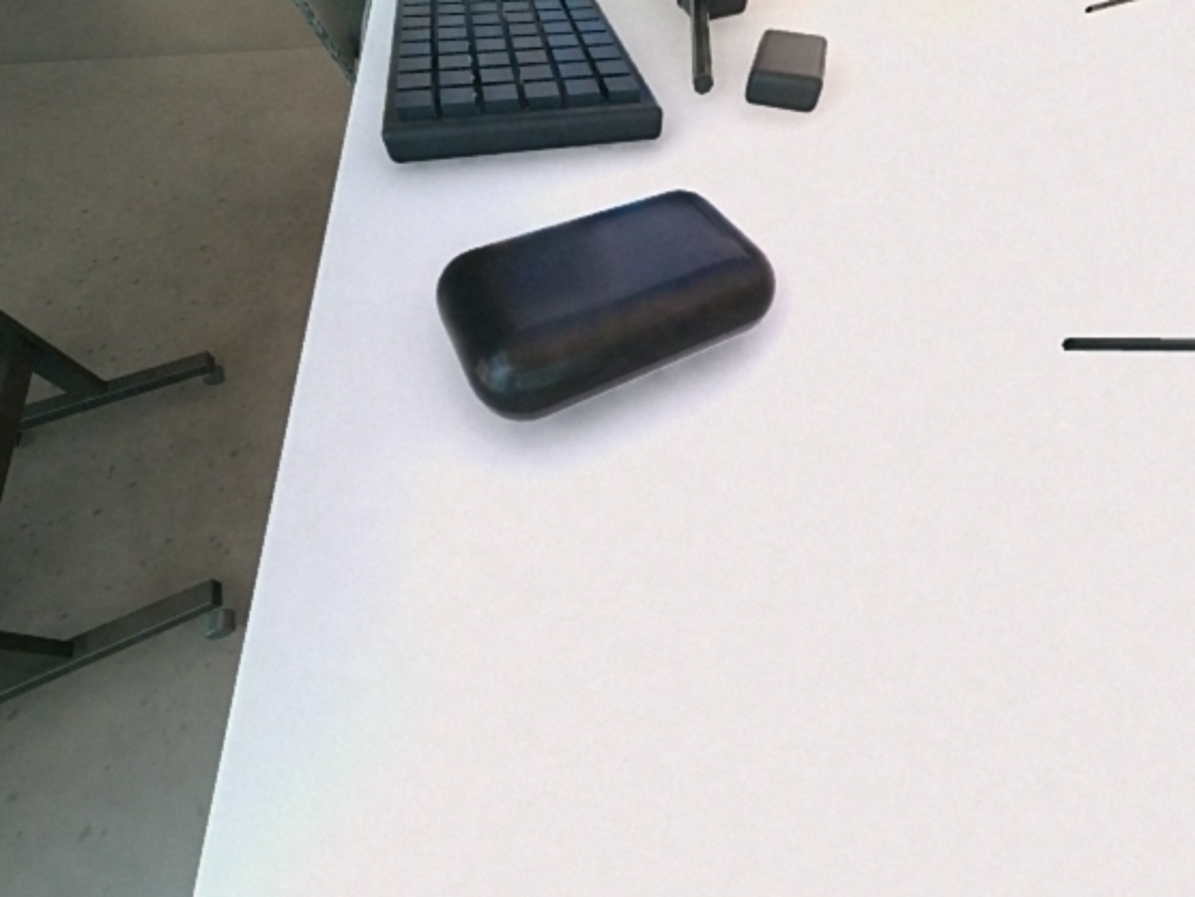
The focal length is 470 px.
**From end to end, how long is the black rounded box @ (x=514, y=312)?
1) 54.7 centimetres 2) 9.0 centimetres 3) 30.0 centimetres 4) 16.5 centimetres**
2) 9.0 centimetres

**Exceeds 3 centimetres in width: the black rounded box @ (x=514, y=312)?
1) Yes 2) No**
1) Yes

**the keyboard @ (x=506, y=7) or the black rounded box @ (x=514, y=312) nearer to camera
1) the black rounded box 2) the keyboard**
1) the black rounded box

